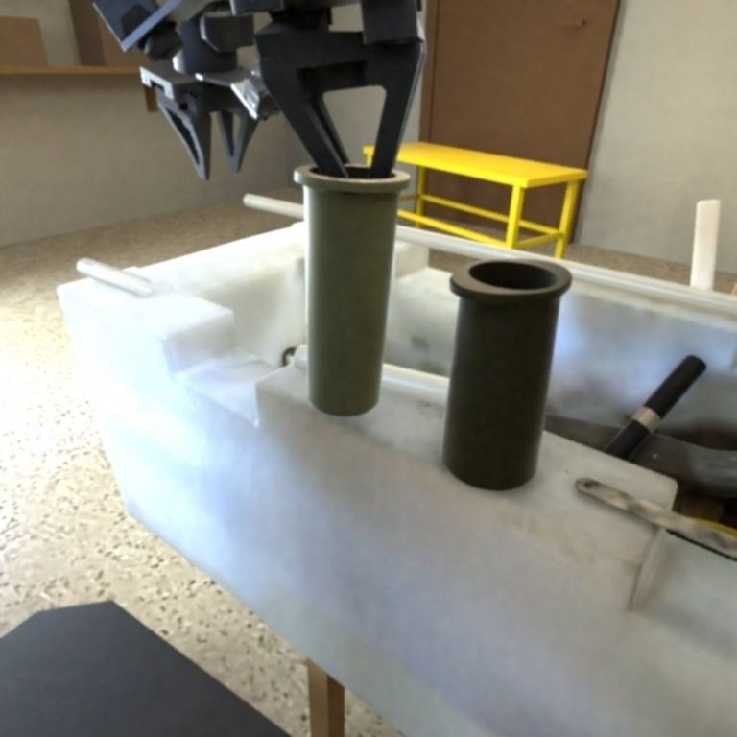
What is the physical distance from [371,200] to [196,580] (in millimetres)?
974

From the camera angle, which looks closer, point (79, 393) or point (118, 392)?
point (118, 392)

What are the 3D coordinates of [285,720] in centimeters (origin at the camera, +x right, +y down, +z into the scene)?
(-12.1, 51.2, 82.1)

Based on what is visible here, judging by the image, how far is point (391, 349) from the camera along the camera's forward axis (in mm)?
679

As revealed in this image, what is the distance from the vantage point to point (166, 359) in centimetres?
42.2

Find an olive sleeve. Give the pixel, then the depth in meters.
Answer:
(334,220), 0.245 meters

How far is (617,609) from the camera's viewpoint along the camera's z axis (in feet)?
0.819

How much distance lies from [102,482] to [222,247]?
0.875 m

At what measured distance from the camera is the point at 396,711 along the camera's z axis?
0.418 meters

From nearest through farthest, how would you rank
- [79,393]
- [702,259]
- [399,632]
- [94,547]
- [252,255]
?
[399,632] → [252,255] → [94,547] → [702,259] → [79,393]

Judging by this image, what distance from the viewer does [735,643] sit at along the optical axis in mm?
237

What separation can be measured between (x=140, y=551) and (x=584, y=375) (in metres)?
0.924

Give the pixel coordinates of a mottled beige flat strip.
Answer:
(712, 537)

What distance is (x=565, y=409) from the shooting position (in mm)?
563

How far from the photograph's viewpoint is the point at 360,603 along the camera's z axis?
1.260 feet

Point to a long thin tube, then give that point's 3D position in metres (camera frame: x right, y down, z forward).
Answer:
(441, 241), at (0.079, -0.137, 0.609)

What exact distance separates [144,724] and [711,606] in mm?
564

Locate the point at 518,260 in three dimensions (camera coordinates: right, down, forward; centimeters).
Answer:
(6.9, -5.0, 26.1)

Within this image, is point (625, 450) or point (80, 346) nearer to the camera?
point (625, 450)

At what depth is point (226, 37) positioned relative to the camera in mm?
482
